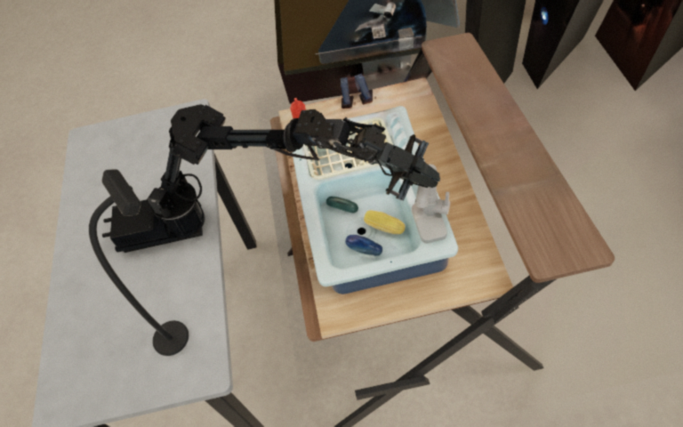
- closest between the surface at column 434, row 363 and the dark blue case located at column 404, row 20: the surface at column 434, row 363
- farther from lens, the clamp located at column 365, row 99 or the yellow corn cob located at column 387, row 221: the clamp
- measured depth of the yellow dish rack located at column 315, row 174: 115.6 cm
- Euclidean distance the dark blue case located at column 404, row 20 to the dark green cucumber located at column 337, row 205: 74.0 cm
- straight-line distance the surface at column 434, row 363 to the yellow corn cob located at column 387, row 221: 36.1 cm
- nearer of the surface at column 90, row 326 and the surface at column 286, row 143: the surface at column 286, row 143
